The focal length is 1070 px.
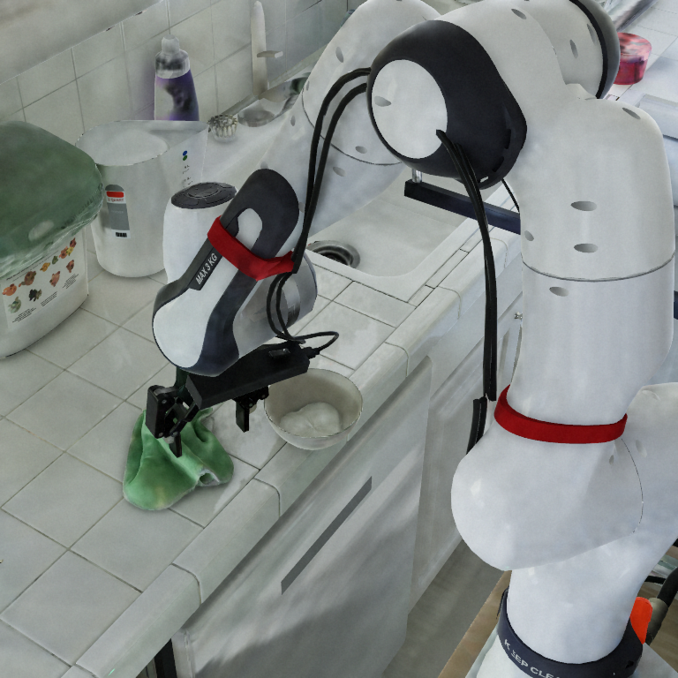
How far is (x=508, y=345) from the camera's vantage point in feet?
6.61

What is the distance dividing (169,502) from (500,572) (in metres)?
1.23

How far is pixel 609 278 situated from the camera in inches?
28.98

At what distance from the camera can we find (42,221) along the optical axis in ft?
4.59

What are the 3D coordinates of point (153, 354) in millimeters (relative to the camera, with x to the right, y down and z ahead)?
(-263, 22, 1506)

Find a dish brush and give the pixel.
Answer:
[220, 133]

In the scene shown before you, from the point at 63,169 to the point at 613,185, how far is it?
0.94 metres

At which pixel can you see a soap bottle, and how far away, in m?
(178, 89), 1.759 m

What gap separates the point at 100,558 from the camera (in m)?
1.24

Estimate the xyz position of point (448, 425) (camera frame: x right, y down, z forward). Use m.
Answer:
(0.192, 0.151, 1.873)

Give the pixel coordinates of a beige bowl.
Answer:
[322, 407]

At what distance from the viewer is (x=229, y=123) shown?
6.353ft

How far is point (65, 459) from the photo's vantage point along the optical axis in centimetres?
135.2

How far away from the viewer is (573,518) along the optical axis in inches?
31.45

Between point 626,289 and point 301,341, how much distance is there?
439 millimetres

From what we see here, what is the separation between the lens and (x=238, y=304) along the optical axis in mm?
968

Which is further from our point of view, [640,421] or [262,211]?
[262,211]

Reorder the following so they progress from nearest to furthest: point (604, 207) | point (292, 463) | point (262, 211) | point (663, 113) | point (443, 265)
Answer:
point (604, 207), point (262, 211), point (292, 463), point (443, 265), point (663, 113)

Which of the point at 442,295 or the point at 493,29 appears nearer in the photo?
the point at 493,29

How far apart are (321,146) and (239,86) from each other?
1.21 meters
